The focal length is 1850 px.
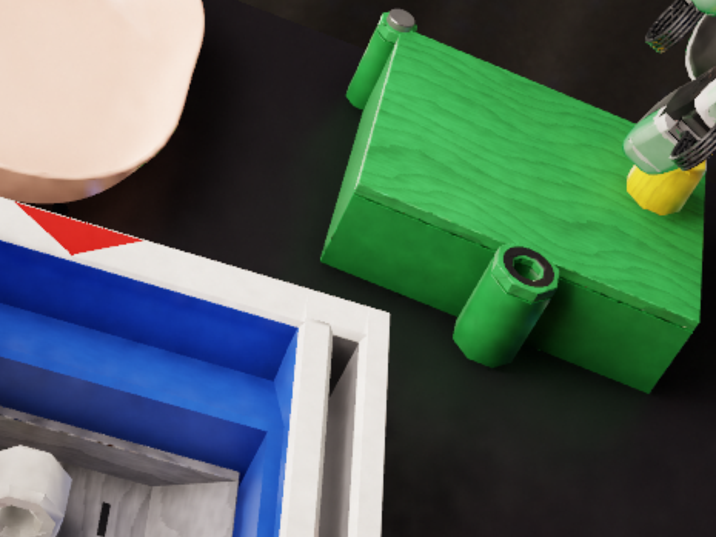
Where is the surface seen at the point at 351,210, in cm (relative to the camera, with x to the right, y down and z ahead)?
(-0.2, -1.7, 53.5)

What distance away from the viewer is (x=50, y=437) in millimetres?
437

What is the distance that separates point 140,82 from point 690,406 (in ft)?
0.644

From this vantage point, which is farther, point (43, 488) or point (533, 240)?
point (533, 240)

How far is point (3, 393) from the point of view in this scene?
0.434 m

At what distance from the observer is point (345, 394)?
0.465 meters

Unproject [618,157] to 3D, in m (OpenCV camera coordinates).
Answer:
(0.082, -0.035, 0.584)

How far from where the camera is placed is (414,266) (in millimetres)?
545

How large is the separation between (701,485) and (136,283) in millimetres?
189

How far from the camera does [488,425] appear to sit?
52.9cm

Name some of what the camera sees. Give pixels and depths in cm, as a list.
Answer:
- white ring (30,485): 40.9 cm
- green box (601,268): 54.1 cm

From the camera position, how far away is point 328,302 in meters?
0.471

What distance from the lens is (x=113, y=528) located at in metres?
0.434

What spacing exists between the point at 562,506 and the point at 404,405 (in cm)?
5.2

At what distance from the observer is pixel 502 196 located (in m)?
0.548

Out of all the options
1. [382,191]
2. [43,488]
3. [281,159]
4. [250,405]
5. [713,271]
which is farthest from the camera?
[713,271]

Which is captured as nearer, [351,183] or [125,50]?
[351,183]

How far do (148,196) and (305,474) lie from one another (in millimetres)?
145
